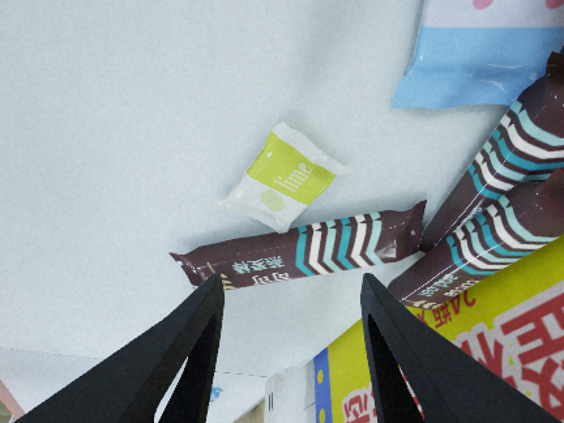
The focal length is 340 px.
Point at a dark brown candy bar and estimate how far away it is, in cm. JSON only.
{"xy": [302, 243], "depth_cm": 18.1}
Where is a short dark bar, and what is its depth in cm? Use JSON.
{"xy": [530, 152], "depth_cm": 12.8}
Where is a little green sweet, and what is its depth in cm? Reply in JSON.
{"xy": [259, 193], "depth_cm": 16.2}
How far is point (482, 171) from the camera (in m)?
0.14
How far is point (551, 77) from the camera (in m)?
0.11
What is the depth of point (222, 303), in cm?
13.1
